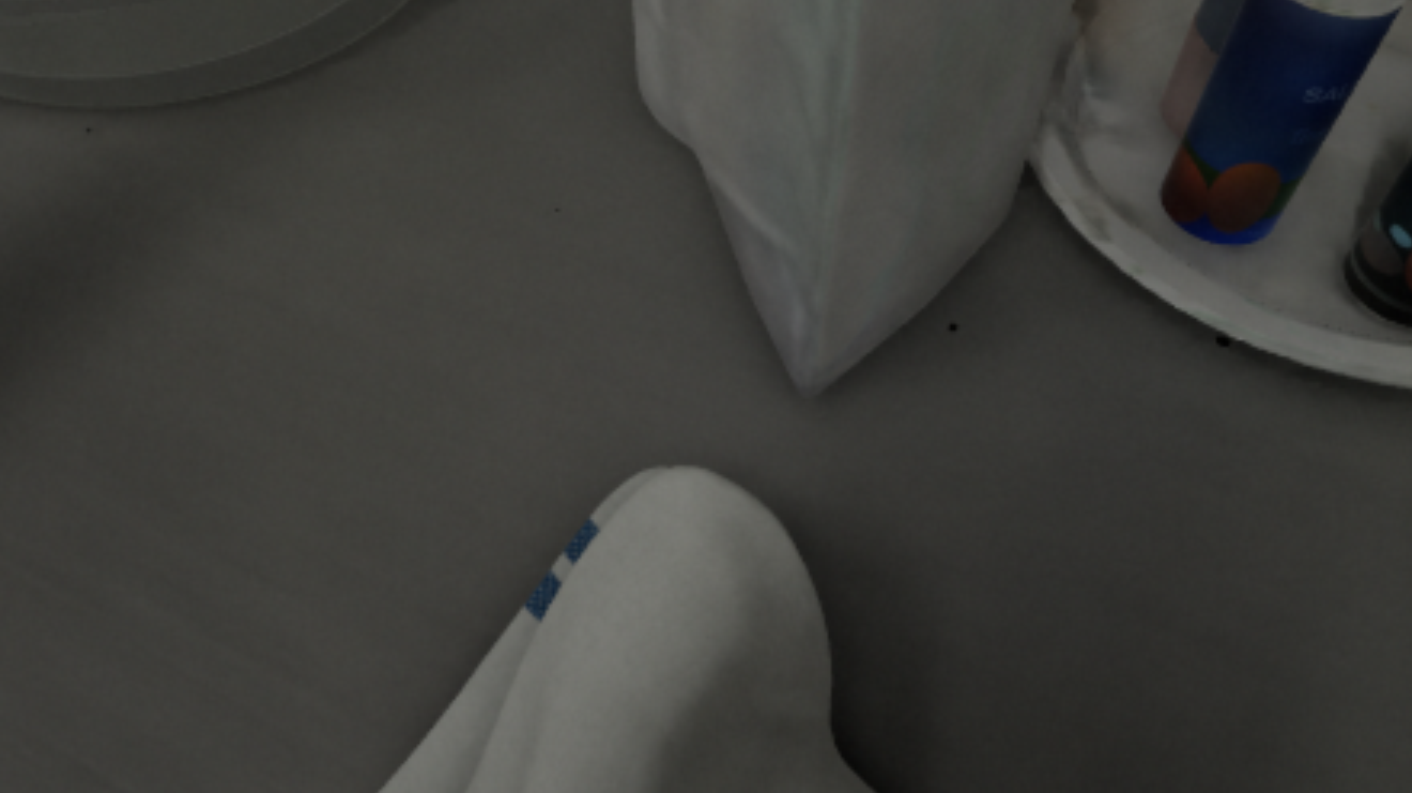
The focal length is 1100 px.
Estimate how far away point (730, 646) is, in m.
0.224
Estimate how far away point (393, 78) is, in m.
0.410
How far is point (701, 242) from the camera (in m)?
0.364
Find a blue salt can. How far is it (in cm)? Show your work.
Pixel: (1323, 11)
Edges: (1219, 55), (1334, 121)
Size in the image = sqrt((1334 - 1219)^2 + (121 - 55)^2) = 133 px
True size: about 3.9 cm
Depth = focal length * true size / size in the image = 1100 * 3.9 / 133 = 32.3 cm
